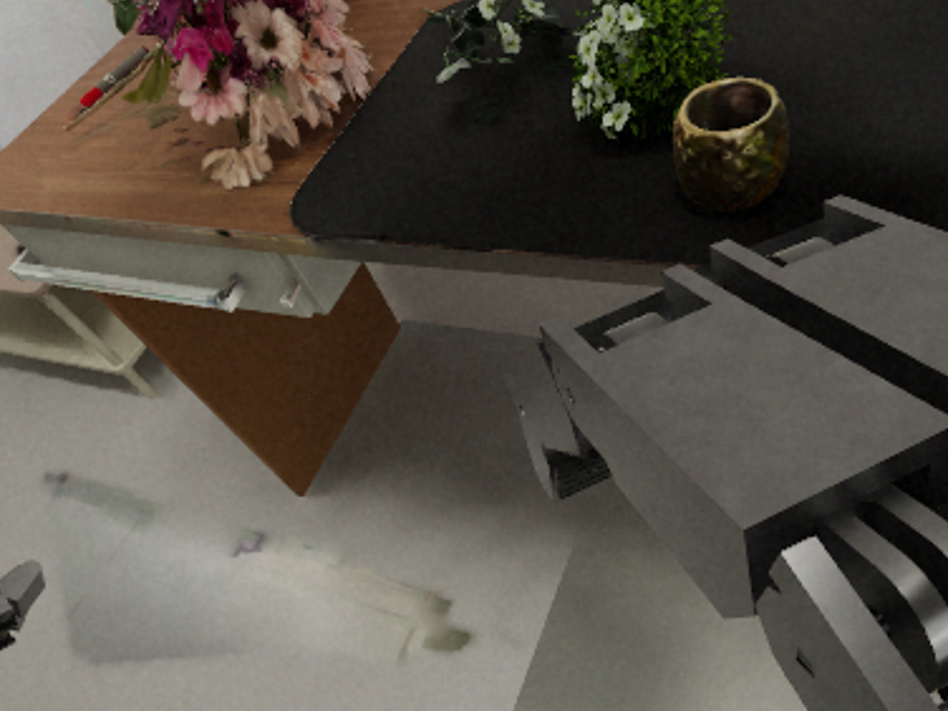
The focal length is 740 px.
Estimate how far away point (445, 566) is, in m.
1.271
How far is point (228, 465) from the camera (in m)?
1.525
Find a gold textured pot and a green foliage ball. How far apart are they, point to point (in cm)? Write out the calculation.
Gold textured pot: pixel (750, 162), depth ≈ 47.6 cm
Green foliage ball: pixel (651, 81), depth ≈ 54.6 cm
Offset in the image plane ≈ 9.9 cm
Depth offset = 54.6 − 47.6 = 7.0 cm
Total distance = √(offset in the image plane² + depth offset²) = √(9.9² + 7.0²) = 12.1 cm
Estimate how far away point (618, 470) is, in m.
0.103
